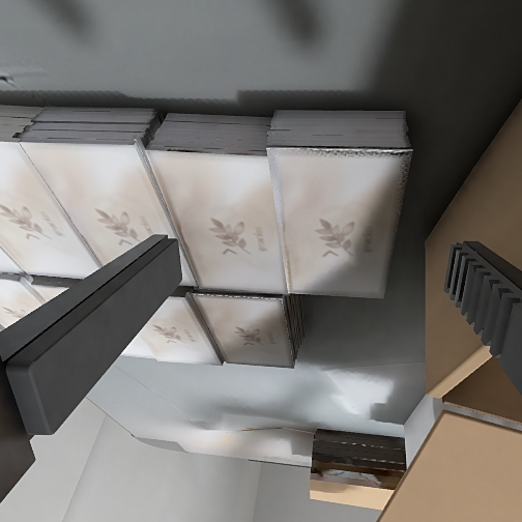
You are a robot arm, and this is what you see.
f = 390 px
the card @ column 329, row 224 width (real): 5.1 centimeters.
